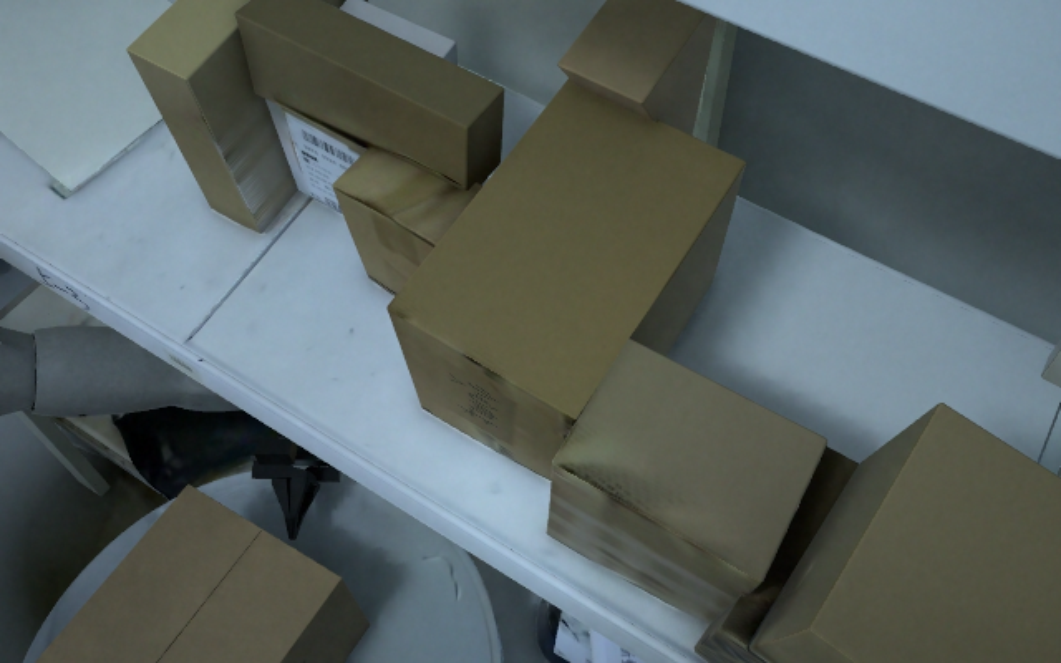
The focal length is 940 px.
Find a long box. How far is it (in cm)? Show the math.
Pixel: (330, 91)
Endpoints: (237, 24), (502, 150)
Apparent span = √((502 − 237)² + (150 − 24)²) = 293 px
Physical span ≈ 22.6 cm
Distance from the camera = focal length × physical span ÷ apparent span = 940 × 22.6 ÷ 293 = 72.5 cm
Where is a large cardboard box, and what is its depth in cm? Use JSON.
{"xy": [486, 350], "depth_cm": 63.2}
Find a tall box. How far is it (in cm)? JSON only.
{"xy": [206, 63], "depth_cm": 72.1}
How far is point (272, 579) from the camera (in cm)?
104.7
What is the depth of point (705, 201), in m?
0.683
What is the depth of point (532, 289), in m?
0.653
